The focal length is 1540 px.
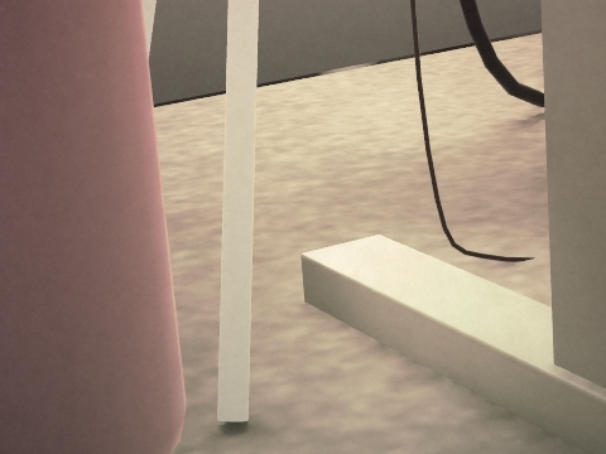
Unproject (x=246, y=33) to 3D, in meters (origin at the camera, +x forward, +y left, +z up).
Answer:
(0.901, 0.033, 0.113)

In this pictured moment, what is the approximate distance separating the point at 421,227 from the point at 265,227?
0.131 metres

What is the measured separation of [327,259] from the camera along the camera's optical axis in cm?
106.8

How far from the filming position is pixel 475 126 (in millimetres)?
1562

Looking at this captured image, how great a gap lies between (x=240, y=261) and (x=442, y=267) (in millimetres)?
188

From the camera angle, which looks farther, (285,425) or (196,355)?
(196,355)

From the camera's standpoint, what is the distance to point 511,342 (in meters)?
0.890

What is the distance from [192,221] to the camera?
4.315 feet

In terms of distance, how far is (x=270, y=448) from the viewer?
2.835 feet

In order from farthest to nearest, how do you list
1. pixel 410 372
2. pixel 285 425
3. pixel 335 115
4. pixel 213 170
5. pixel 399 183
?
1. pixel 335 115
2. pixel 213 170
3. pixel 399 183
4. pixel 410 372
5. pixel 285 425

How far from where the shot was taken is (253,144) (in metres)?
0.901

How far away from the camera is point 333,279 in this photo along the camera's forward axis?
1048 millimetres

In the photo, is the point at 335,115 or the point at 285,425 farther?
the point at 335,115

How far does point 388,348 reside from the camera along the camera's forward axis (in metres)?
0.995

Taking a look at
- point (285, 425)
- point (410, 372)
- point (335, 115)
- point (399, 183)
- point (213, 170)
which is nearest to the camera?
point (285, 425)

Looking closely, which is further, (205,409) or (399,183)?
(399,183)

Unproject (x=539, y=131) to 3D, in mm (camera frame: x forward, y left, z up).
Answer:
(1520, -235, 95)

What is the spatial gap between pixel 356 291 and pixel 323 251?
71mm

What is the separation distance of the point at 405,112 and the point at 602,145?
87.9cm

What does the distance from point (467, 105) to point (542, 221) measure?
445 millimetres

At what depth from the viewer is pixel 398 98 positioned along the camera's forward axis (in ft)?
5.638

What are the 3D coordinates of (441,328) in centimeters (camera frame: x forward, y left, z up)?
(93.4, -8.4, -6.2)

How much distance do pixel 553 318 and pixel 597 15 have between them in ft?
0.584
